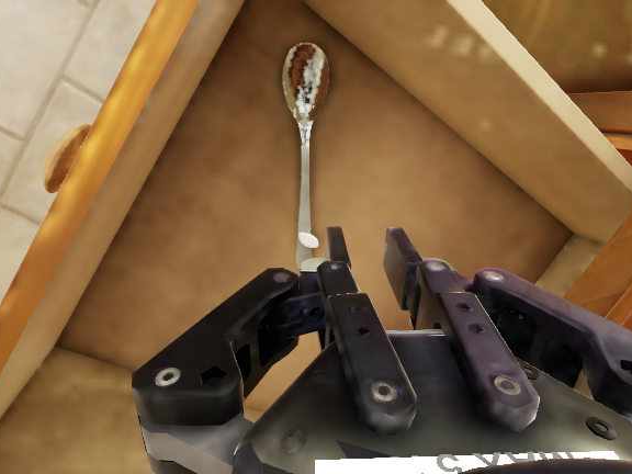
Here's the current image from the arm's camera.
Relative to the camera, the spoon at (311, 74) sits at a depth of 261 mm.
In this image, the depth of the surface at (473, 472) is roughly 40 mm.
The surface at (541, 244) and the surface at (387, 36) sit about 274 mm from each other.
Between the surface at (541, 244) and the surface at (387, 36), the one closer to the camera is the surface at (387, 36).
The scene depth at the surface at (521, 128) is 224 mm.
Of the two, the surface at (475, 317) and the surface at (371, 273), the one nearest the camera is the surface at (475, 317).
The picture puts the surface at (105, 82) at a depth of 773 mm.
